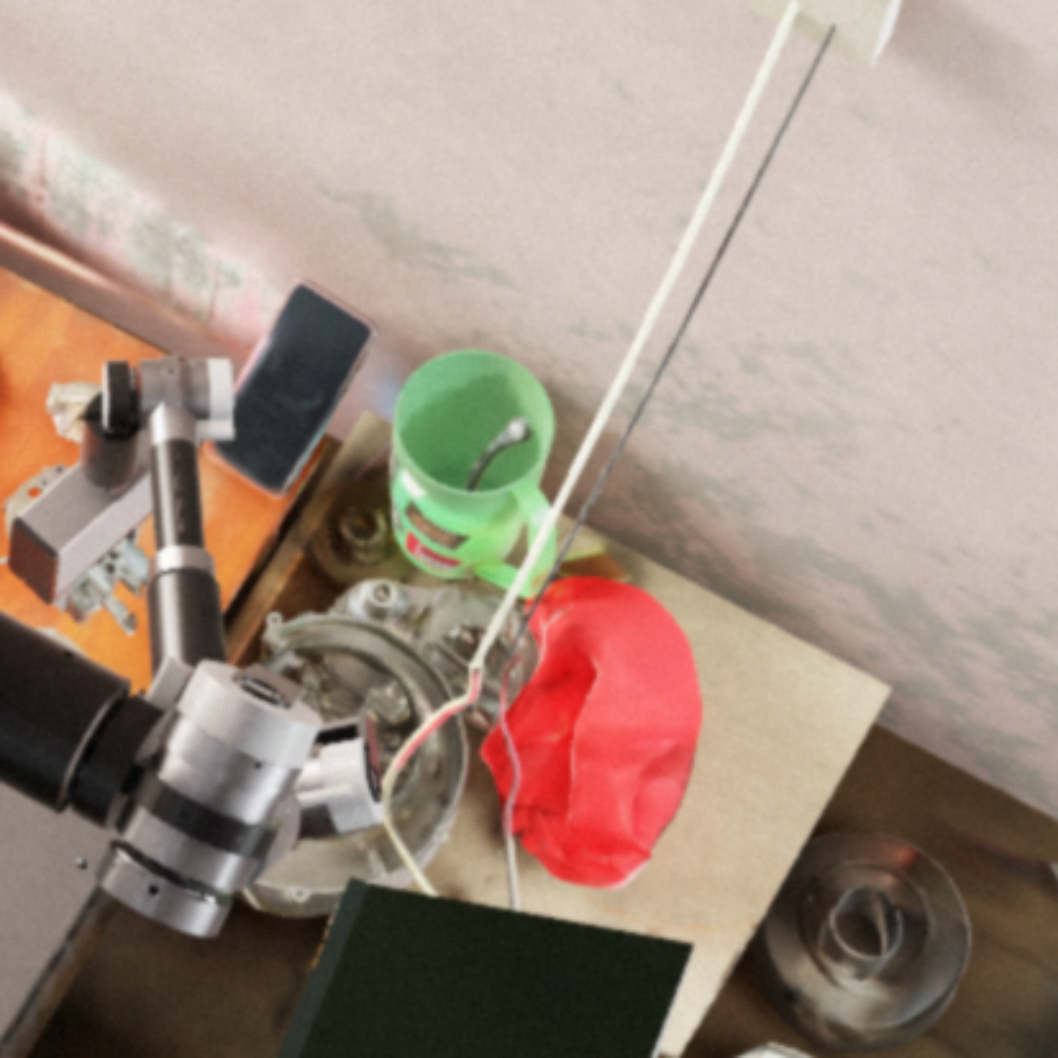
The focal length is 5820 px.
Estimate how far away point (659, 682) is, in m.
4.465
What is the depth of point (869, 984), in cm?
457.0
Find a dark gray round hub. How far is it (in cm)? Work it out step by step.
Location: (836, 982)
Edges: (809, 1042), (918, 848)
Span in pixels = √((918 − 809)² + (1042 − 848)²) = 223 px
True span ≈ 17.9 cm
Distance from the camera = focal length × true span ÷ span in pixels = 5820 × 17.9 ÷ 223 = 467.2 cm
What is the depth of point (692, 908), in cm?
452.8
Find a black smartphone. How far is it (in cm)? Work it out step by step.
Location: (308, 339)
Edges: (238, 478), (341, 299)
Span in pixels = √((341 − 238)² + (478 − 299)²) = 207 px
True span ≈ 16.5 cm
Distance from the camera = focal length × true span ÷ span in pixels = 5820 × 16.5 ÷ 207 = 463.9 cm
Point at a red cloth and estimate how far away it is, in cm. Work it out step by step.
Location: (644, 721)
Edges: (563, 880), (638, 589)
Span in pixels = √((638 − 563)² + (880 − 589)²) = 301 px
True span ≈ 23.4 cm
Distance from the camera = focal length × true span ÷ span in pixels = 5820 × 23.4 ÷ 301 = 452.5 cm
